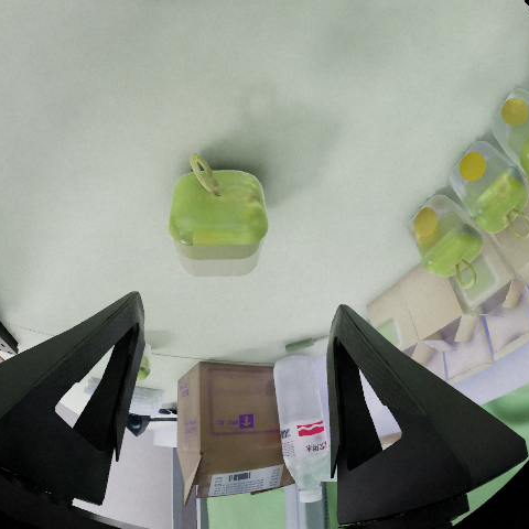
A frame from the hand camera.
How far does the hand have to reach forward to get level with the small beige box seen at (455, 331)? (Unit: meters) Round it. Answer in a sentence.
In the pointing direction, the distance still to close between the jaws and the small beige box seen at (455, 331) is 0.07 m.
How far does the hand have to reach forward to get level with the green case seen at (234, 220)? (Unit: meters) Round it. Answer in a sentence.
In the pointing direction, the distance still to close between the jaws and the green case seen at (234, 220) is 0.03 m.
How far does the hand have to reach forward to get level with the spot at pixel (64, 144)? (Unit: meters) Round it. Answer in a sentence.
In the pointing direction, the distance still to close between the jaws and the spot at pixel (64, 144) is 0.06 m.
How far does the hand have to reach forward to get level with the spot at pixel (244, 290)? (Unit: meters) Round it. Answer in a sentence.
In the pointing direction, the distance still to close between the jaws and the spot at pixel (244, 290) is 0.11 m.
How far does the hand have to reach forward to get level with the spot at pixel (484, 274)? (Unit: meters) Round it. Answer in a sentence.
In the pointing direction, the distance still to close between the jaws and the spot at pixel (484, 274) is 0.06 m.
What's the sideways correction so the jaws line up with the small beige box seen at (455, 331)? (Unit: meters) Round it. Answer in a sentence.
Measured left/right from the fingertips, the small beige box seen at (455, 331) sits 0.22 m to the right.
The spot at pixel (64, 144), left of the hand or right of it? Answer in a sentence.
In this image, the spot at pixel (64, 144) sits on the gripper's left.
